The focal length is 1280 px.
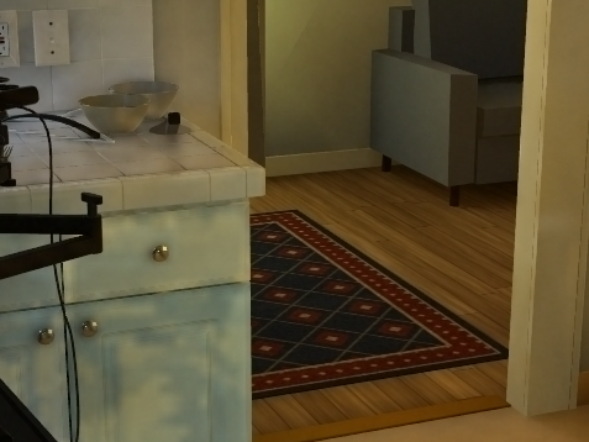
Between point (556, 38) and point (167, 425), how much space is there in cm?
145.8

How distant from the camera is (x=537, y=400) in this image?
11.313 feet

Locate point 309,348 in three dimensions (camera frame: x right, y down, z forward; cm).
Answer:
(4.5, 39.0, 390.9)

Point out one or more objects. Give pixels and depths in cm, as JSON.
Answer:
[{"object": "bowl", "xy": [116, 117], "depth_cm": 254.0}, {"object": "utensil", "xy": [163, 129], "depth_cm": 260.6}]

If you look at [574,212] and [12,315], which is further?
[574,212]

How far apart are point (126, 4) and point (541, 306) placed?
4.481 feet

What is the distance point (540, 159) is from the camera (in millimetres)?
3261

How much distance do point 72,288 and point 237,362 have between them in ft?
1.160

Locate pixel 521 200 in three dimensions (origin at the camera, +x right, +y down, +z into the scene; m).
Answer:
(0.595, -0.053, 3.360)

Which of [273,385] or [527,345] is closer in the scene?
[527,345]

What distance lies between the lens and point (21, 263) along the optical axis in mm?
1695

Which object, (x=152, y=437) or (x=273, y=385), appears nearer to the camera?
(x=152, y=437)

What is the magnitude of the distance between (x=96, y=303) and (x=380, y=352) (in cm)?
175.8

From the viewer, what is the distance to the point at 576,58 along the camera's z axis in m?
3.213

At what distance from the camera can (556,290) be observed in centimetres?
337.6

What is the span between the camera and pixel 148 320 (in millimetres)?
2293

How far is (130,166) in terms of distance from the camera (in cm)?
231.2

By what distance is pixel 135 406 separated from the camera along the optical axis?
2.326 meters
